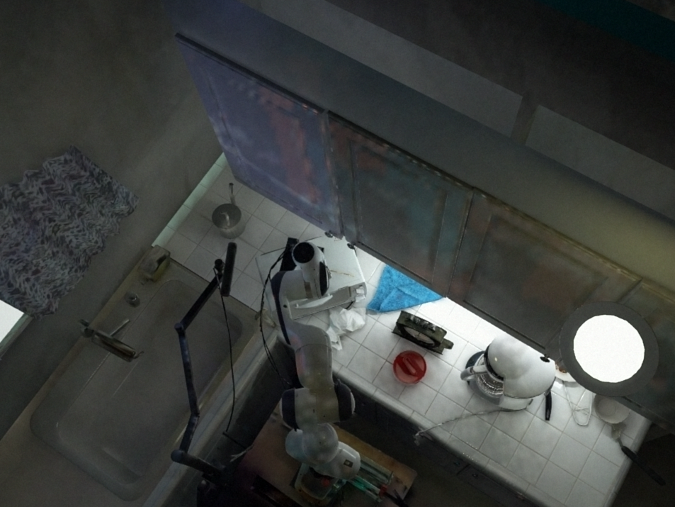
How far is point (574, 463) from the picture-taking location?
2555 mm

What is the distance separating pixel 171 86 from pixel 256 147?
594 millimetres

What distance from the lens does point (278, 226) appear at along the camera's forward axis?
295.0 cm

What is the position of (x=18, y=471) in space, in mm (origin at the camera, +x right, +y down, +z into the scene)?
(-1163, 792, 2662)

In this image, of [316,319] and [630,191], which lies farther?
[316,319]

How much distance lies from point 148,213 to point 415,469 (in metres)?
1.744

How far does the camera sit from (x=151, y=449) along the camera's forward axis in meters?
2.855

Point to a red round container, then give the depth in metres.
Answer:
(411, 361), 2.661 metres

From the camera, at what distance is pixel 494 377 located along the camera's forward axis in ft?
7.835

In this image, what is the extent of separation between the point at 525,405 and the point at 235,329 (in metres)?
1.176

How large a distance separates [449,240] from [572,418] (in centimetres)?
110.9

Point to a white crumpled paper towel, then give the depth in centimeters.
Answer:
(341, 325), 274.8 centimeters

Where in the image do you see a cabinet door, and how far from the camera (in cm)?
(537,293), 184.5 cm

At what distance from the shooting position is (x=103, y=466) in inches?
105.37

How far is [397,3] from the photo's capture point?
1.712 meters

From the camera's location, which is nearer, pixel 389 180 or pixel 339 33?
pixel 389 180

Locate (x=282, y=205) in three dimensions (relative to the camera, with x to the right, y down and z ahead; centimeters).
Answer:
(-18.1, -15.8, 242.6)

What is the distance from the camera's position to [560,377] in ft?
8.652

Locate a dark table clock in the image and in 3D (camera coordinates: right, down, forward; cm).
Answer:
[431, 332], at (33.1, 27.6, 256.4)

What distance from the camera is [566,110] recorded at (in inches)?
66.37
